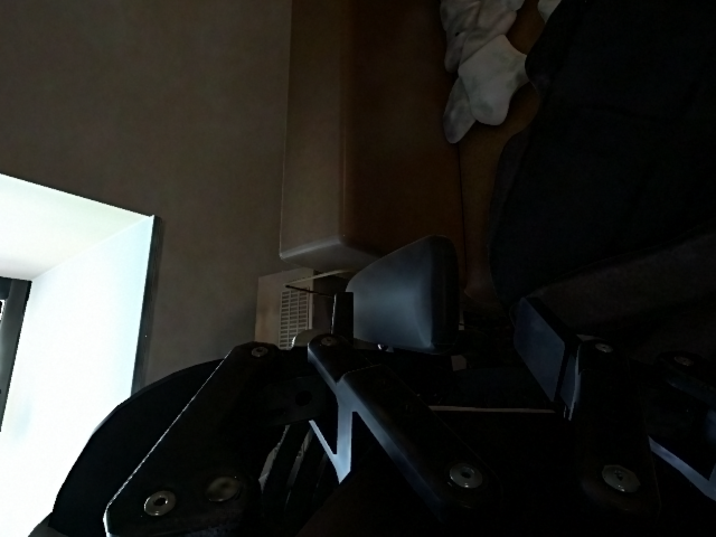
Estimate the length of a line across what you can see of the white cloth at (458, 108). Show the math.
Actual span ≈ 4.2 cm
Endpoints: (444, 114), (470, 105)
Apparent span = √((470 - 444)² + (114 - 105)²) = 28 px
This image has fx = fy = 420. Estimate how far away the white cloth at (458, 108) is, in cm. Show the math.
Depth = focal length · actual span / apparent span = 420 · 4.2 / 28 = 63.0 cm
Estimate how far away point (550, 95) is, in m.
0.471
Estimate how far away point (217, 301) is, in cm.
57.9
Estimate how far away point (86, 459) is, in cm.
26.2
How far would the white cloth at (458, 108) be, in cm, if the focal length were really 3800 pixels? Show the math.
Depth = focal length · actual span / apparent span = 3800 · 4.2 / 28 = 570.0 cm
